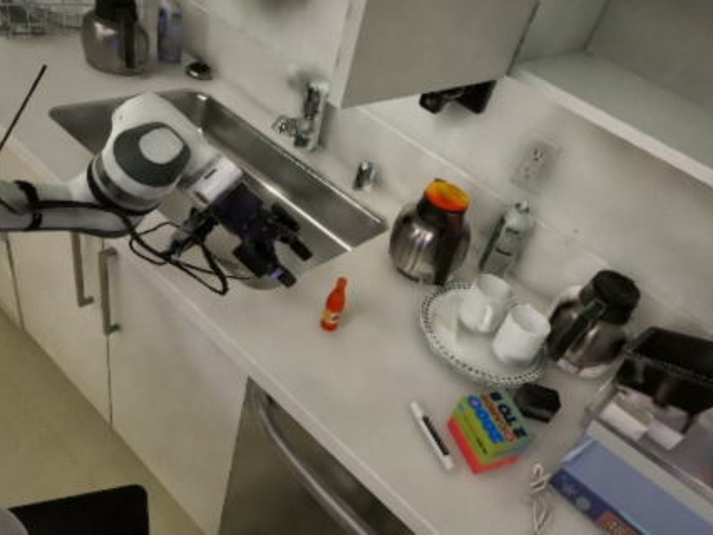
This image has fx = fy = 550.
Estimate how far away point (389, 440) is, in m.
0.832
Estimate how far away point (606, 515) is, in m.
0.801
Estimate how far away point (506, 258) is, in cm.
118.4
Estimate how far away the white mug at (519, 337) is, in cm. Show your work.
Actual span ≈ 11.5 cm
Opposite edges: (505, 364), (536, 309)
Span in pixels = √((536 - 505)² + (364 - 309)²) = 63 px
Depth = focal length · actual span / span in pixels = 550 · 11.5 / 63 = 100.4 cm
